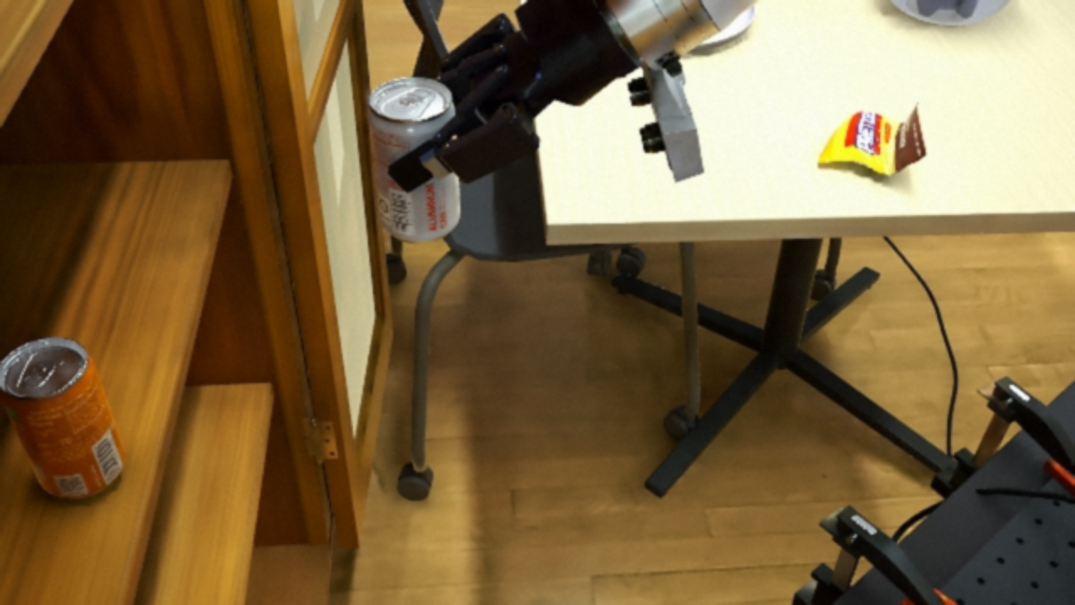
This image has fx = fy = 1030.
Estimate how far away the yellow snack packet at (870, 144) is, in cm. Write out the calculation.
True span ≈ 10.8 cm
Edge pixels: (821, 151), (921, 137)
Apparent span = √((921 − 821)² + (151 − 137)²) = 101 px
Depth = focal length × true span ÷ apparent span = 1030 × 10.8 ÷ 101 = 110.1 cm
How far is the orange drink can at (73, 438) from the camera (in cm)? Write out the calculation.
True span ≈ 11.1 cm
Edge pixels: (29, 343), (98, 492)
Apparent span = √((98 − 29)² + (492 − 343)²) = 164 px
Depth = focal length × true span ÷ apparent span = 1030 × 11.1 ÷ 164 = 69.7 cm
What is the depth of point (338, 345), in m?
1.236
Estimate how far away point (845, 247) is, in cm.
217.6
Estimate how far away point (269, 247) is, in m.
1.087
